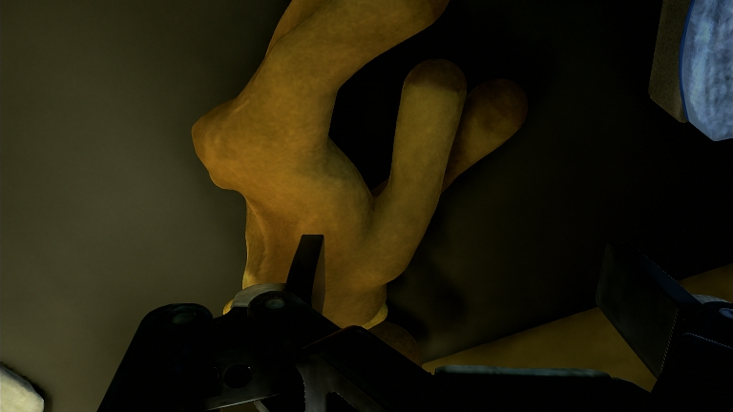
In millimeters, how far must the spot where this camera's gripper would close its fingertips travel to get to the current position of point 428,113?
60

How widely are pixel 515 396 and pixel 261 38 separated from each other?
191 millimetres

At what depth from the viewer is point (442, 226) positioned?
0.28m

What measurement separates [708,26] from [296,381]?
178 mm

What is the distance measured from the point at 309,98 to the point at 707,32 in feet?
0.46

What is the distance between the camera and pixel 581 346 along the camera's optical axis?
0.29m

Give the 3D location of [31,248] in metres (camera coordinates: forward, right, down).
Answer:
(0.295, -0.189, 0.024)

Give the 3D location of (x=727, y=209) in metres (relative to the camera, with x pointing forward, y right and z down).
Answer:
(0.271, 0.187, 0.002)

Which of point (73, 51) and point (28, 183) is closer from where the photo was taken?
point (73, 51)

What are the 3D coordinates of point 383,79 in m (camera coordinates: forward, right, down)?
(0.240, 0.008, -0.058)

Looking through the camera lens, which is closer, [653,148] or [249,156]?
[249,156]

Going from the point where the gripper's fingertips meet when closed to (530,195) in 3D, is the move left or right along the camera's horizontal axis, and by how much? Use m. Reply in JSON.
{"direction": "right", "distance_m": 0.055}

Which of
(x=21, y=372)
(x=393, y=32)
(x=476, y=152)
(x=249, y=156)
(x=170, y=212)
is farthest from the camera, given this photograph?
(x=21, y=372)

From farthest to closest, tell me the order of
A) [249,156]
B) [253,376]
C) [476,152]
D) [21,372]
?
[21,372]
[476,152]
[249,156]
[253,376]

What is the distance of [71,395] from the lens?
1.178 ft

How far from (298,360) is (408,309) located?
219 mm

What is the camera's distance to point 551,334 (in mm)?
304

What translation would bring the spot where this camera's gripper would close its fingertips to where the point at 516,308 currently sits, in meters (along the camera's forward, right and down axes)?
(0.137, 0.059, 0.047)

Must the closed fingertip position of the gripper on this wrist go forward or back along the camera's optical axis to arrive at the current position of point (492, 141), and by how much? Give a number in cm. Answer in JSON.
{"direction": "forward", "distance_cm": 5.1}

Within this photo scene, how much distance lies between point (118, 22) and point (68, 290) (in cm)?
16.8

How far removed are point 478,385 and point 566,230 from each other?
20.6 cm

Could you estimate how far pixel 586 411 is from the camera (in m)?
0.09

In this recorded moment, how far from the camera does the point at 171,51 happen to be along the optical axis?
236mm

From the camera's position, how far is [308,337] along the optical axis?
0.10m

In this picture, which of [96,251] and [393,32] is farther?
[96,251]

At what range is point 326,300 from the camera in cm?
22.6

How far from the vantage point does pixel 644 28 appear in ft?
0.74
